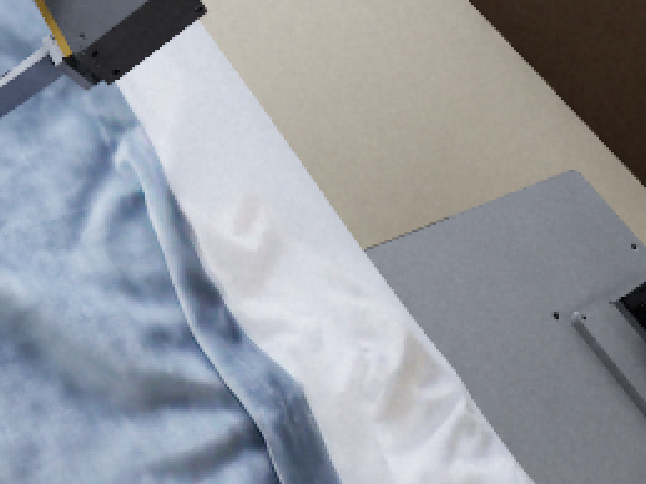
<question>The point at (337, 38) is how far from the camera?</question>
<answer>174 cm</answer>
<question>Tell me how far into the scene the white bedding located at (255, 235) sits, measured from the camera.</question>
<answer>65 cm</answer>
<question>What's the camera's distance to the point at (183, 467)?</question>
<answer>53 cm</answer>
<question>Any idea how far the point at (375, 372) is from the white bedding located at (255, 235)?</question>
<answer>14 cm</answer>
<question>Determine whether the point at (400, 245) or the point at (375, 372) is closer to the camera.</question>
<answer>The point at (375, 372)</answer>
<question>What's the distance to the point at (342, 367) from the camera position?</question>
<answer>61 cm</answer>
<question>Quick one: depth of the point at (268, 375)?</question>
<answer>57 cm</answer>
